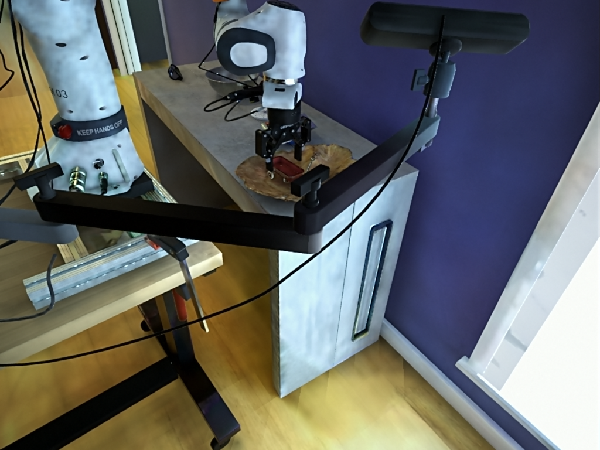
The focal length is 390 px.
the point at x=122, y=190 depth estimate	31 inches
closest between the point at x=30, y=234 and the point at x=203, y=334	the point at x=30, y=234
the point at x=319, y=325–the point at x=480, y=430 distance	24 inches
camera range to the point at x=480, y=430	49 inches
